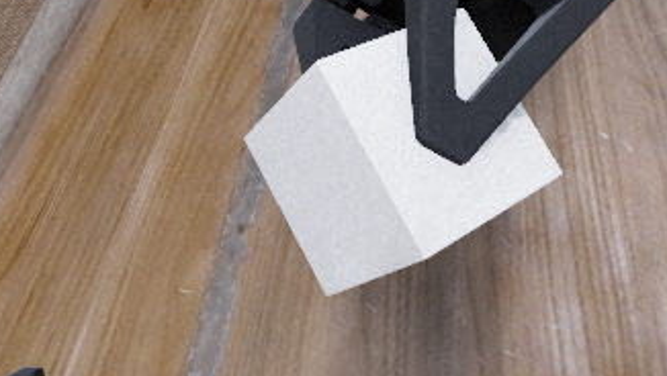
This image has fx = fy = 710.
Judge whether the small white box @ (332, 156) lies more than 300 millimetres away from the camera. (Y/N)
N
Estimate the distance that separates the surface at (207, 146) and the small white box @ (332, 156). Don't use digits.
three hundred ninety-eight millimetres
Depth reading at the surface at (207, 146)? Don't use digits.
five hundred sixty-one millimetres
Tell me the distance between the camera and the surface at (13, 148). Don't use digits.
six hundred forty-three millimetres
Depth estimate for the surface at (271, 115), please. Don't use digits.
one hundred ninety-three millimetres
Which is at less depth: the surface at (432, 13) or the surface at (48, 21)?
the surface at (432, 13)
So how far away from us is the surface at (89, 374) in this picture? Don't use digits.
four hundred sixty-seven millimetres
